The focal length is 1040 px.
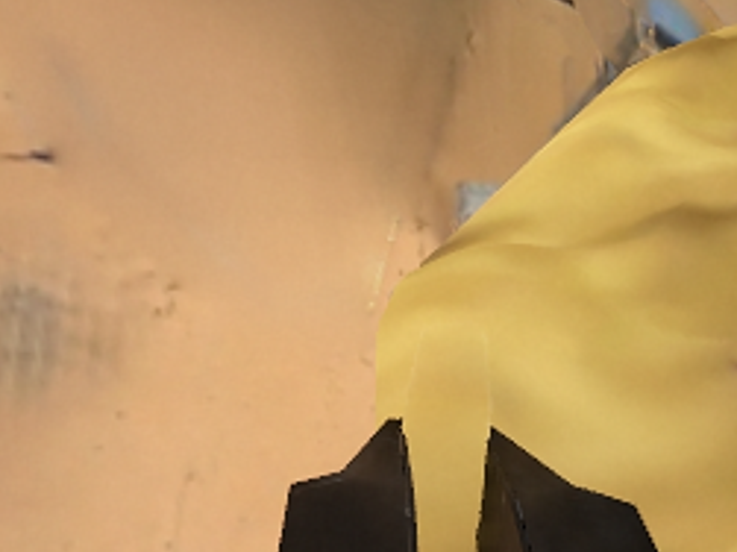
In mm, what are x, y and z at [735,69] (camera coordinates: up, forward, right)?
(37, 193, 66)

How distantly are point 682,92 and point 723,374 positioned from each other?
6.5 cm

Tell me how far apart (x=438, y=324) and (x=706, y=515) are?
4.3 cm

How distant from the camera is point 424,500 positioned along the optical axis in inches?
4.59

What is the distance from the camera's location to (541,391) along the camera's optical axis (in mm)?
131

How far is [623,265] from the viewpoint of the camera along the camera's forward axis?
0.482 feet

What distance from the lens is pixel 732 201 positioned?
159 millimetres

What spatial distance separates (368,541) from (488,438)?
3.6 cm

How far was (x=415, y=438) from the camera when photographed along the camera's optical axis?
118 millimetres

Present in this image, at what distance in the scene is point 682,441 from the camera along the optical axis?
0.442 ft

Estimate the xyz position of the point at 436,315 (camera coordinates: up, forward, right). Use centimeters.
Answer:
(-0.5, 13.6, 0.9)

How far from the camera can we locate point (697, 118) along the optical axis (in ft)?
0.61

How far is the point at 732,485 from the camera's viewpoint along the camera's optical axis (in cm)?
13.5

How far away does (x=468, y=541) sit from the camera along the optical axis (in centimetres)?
11.9

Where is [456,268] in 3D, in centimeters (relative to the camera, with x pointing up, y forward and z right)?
(0.1, 14.5, 1.2)

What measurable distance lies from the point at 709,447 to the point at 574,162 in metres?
0.05
